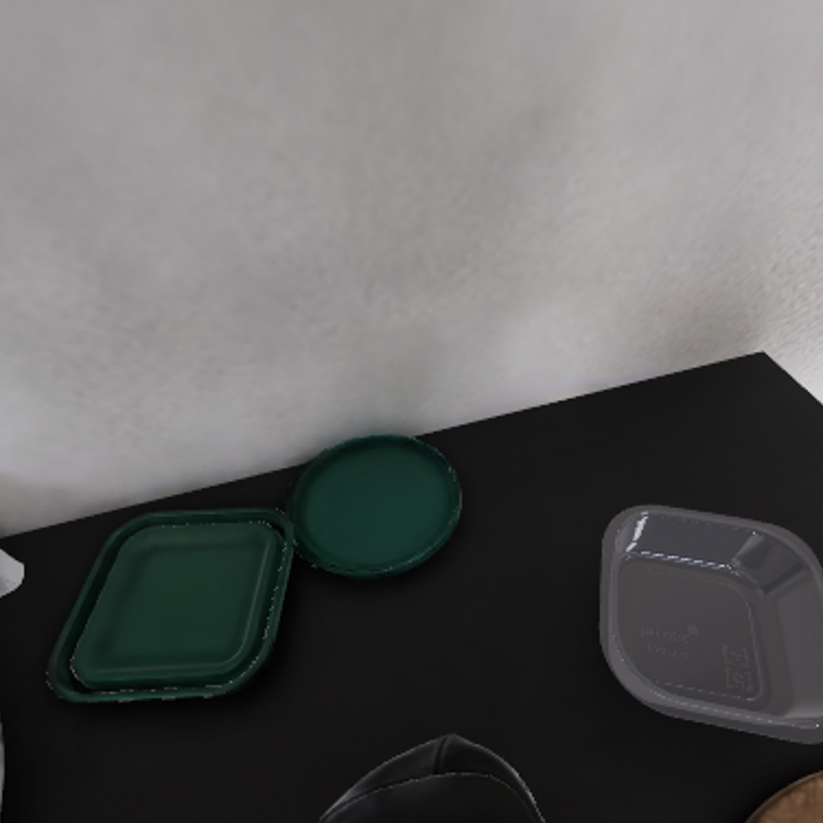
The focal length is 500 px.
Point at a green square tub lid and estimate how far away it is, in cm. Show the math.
Location: (215, 605)
Opposite edges: (74, 605), (281, 605)
Size in the image = 281 - 74 = 207 px
True size ≈ 9.2 cm
Depth = focal length · true size / size in the image = 500 · 9.2 / 207 = 22.2 cm
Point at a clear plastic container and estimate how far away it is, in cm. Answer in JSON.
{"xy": [767, 603], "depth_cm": 22.9}
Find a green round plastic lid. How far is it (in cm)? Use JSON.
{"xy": [357, 489], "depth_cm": 27.1}
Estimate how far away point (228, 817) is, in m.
0.183
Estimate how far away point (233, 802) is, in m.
0.186
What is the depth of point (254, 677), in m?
0.210
